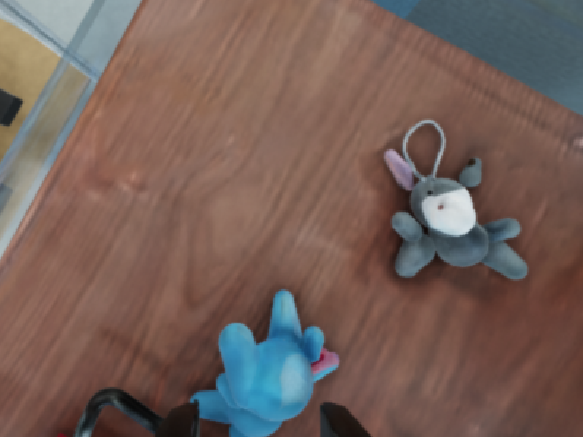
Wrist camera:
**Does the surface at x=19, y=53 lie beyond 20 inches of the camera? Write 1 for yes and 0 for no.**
1

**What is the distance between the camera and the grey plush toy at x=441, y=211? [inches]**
It's 9.1 inches away.

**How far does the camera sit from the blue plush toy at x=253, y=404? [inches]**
8.6 inches.

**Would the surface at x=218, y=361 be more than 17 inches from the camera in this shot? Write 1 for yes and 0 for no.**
0

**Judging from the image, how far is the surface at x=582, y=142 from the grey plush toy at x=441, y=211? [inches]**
That's roughly 4.8 inches.

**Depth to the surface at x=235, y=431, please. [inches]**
Looks like 9.5 inches.

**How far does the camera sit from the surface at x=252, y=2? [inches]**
About 9.8 inches.

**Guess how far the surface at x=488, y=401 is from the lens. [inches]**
Its depth is about 11.2 inches.

